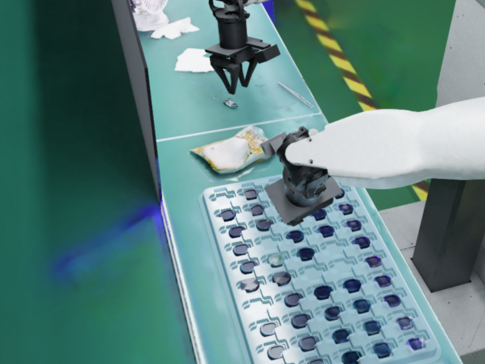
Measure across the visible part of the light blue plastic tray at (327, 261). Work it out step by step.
Actual span ≈ 28.6 cm
Opposite edges: (227, 302), (390, 254)
Apparent span = √((390 - 227)² + (302 - 254)²) = 170 px
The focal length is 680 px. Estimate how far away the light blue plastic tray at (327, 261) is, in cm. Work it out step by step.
Distance from the camera = focal length · actual span / apparent span = 680 · 28.6 / 170 = 114.4 cm
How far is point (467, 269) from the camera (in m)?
1.79
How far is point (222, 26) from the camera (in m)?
1.34
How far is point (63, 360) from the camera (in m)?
0.99
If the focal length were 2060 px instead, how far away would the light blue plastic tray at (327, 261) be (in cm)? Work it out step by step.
Distance from the camera = focal length · actual span / apparent span = 2060 · 28.6 / 170 = 346.6 cm
